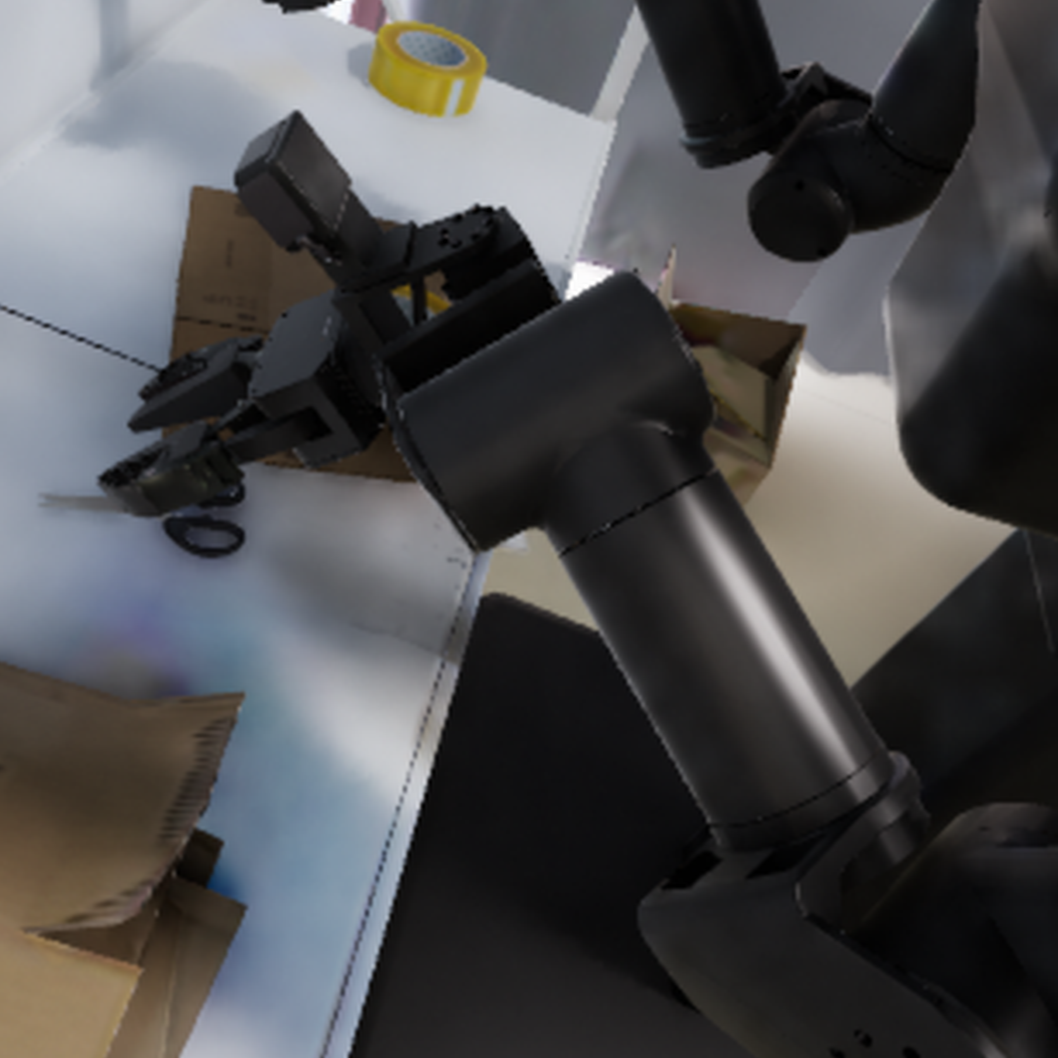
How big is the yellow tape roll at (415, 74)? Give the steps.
Real size ≈ 12.2 cm
Edge pixels: (372, 51), (478, 87)
Size in pixels = √((478 - 372)² + (87 - 51)²) = 112 px
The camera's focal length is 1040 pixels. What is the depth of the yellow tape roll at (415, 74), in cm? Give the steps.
Depth = focal length × real size / size in pixels = 1040 × 12.2 / 112 = 113.3 cm
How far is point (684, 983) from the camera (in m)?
0.393
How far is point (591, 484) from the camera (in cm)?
40.2
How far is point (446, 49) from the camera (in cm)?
120.4
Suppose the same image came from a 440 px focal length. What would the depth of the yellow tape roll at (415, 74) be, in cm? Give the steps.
Depth = focal length × real size / size in pixels = 440 × 12.2 / 112 = 47.9 cm
